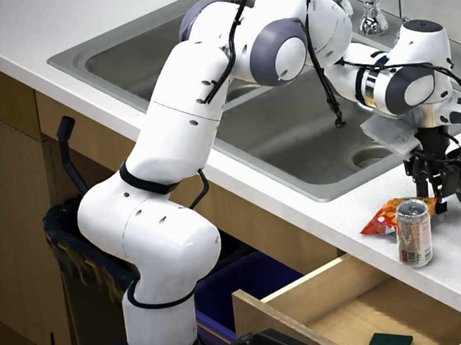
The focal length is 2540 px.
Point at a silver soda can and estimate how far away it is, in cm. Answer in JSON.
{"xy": [407, 219], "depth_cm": 425.1}
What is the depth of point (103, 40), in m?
5.11
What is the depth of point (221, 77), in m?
3.81
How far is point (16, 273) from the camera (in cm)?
548.6
